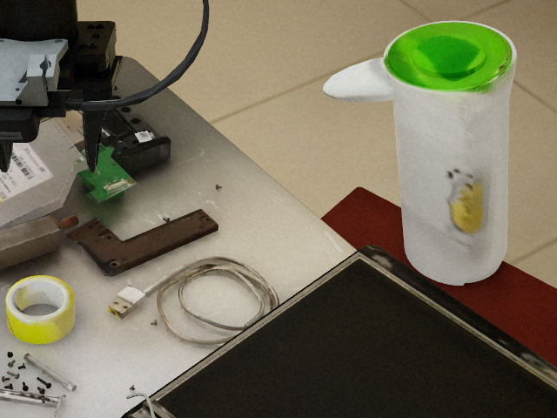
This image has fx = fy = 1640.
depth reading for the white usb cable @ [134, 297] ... 120cm
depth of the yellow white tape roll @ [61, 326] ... 116cm
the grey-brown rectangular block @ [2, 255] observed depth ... 120cm
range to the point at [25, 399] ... 112cm
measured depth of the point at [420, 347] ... 111cm
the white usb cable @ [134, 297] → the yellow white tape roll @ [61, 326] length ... 6cm
